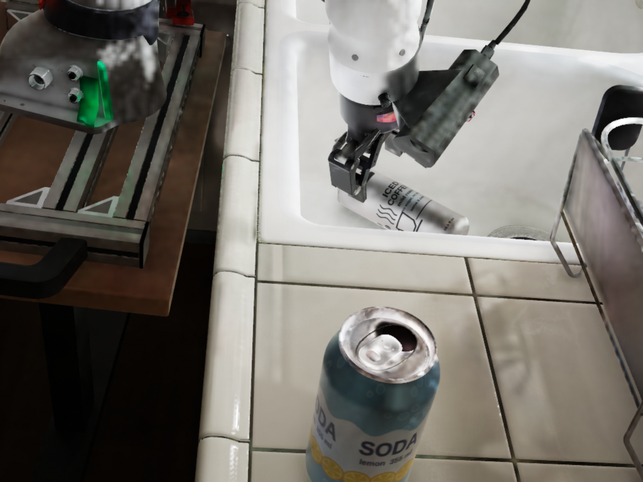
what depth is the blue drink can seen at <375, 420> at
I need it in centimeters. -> Its depth is about 45.9 cm.
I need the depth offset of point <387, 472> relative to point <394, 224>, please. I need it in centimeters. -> Just about -51.8 cm.
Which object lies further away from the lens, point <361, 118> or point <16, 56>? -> Point <16, 56>.
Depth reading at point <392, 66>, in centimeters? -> It's 78.9 cm away.
